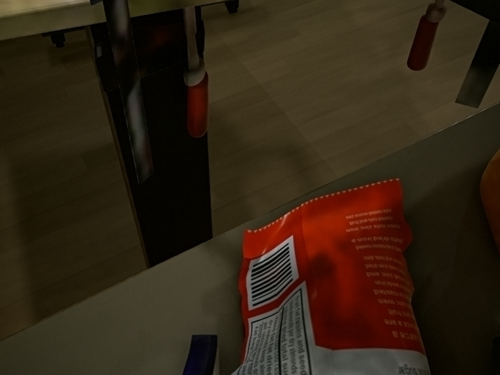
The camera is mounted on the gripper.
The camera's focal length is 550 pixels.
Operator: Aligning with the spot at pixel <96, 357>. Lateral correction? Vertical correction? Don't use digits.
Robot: Left three inches, down zero inches.
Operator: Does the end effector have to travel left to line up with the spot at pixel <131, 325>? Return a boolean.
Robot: True
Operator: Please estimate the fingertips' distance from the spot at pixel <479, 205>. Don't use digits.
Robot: Three inches.
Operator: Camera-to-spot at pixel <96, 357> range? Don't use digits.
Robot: Seven inches.
